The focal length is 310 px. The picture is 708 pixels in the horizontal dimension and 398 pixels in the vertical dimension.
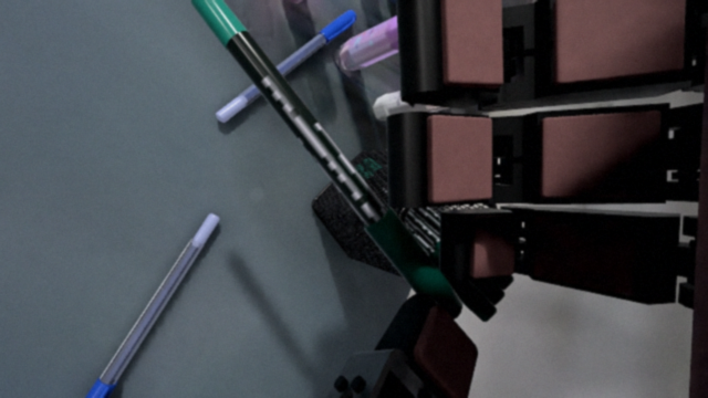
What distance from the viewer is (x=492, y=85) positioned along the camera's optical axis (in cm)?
8.3

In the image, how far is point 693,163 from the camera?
89 mm

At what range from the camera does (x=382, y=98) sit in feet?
0.859

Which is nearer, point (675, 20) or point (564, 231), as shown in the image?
point (675, 20)

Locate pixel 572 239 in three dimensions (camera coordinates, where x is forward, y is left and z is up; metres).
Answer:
(0.109, -0.078, -0.014)

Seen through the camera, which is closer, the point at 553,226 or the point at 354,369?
the point at 354,369

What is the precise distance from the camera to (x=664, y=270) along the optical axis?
0.319 ft

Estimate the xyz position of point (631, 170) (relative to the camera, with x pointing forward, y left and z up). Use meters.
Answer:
(0.086, -0.078, 0.008)

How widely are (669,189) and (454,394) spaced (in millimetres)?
90

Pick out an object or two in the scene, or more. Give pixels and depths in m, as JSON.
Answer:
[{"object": "blue-capped pen", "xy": [151, 309], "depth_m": 0.169}]

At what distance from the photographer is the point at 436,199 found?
82 millimetres

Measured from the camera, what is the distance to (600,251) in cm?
10.4

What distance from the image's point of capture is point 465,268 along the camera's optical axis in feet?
0.383

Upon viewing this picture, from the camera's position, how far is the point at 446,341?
0.094 meters

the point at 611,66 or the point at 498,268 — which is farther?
the point at 498,268

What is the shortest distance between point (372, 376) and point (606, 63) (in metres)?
0.104

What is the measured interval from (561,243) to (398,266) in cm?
6.0

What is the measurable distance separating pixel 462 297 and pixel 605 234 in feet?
0.299
